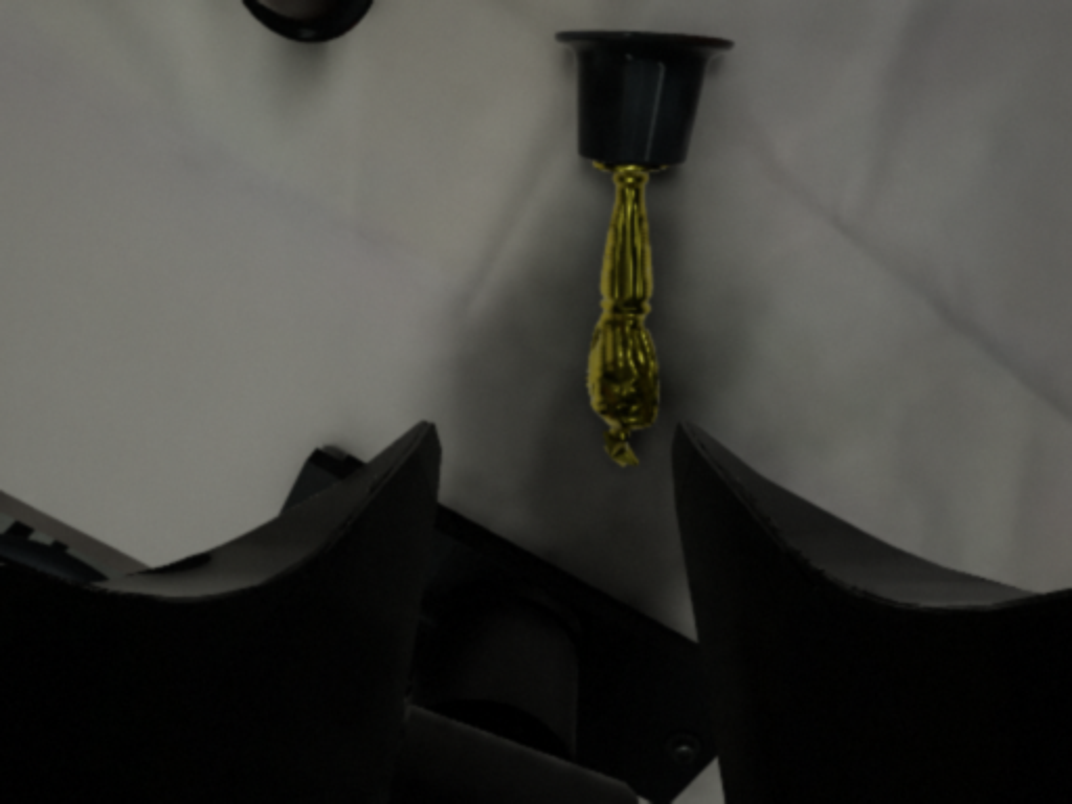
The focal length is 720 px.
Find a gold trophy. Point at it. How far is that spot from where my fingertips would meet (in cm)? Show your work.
Where the fingertips would meet: at (553, 414), depth ≈ 14.5 cm
Gold trophy: at (620, 78), depth ≈ 19.1 cm
Ahead = object depth - fingertip depth = 19.1 - 14.5 = 4.6 cm
Right of the fingertips ≈ 1.9 cm
Down from the fingertips ≈ -8.8 cm
Distance = sqrt(ahead^2 + right^2 + down^2) = sqrt(4.6^2 + 1.9^2 + (-8.8)^2) = 10.1 cm
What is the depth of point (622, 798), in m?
0.192
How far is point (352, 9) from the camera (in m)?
0.225
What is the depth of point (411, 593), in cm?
12.9
